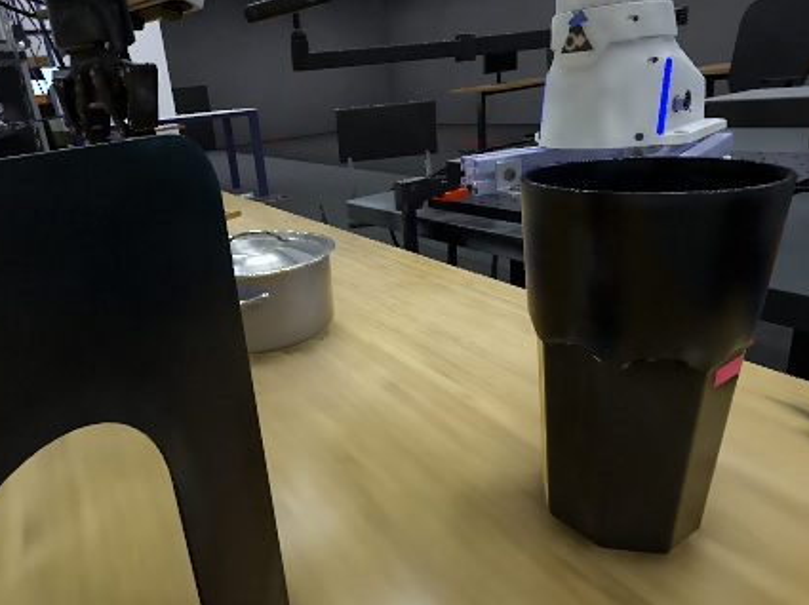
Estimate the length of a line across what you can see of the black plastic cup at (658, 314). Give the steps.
True size: about 14.1 cm
Endpoints: (658, 156), (658, 553)
Size in the image = 553 - 156 = 397 px
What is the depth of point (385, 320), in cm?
41.5
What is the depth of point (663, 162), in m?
0.208
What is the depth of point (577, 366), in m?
0.183
